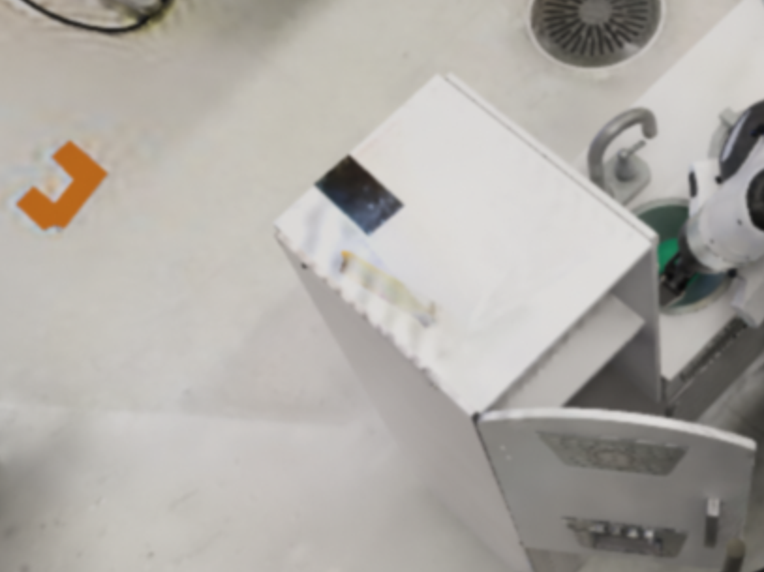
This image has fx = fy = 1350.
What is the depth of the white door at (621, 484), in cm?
135.0
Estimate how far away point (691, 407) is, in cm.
183.0
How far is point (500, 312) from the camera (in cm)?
130.7
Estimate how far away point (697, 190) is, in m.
1.546
